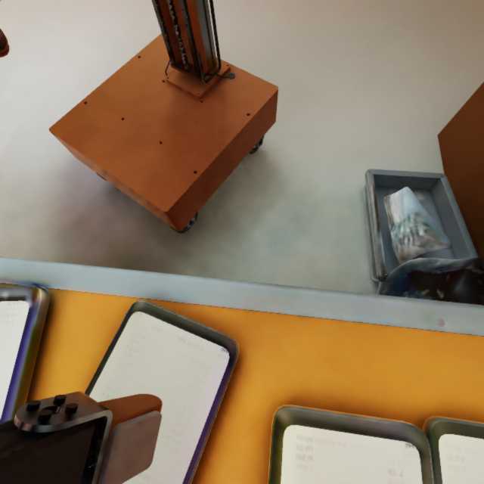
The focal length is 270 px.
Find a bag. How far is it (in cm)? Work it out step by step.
Position in the image: (416, 221)
Endpoints: (398, 190), (425, 252)
Apparent size = sqrt((425 - 398)^2 + (252 - 190)^2) = 68 px
Physical size ≈ 23.2 cm
Distance = focal length * physical size / apparent size = 270 * 23.2 / 68 = 92.1 cm
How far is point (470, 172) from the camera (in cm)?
101.9
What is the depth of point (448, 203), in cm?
102.6
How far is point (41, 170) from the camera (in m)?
1.30
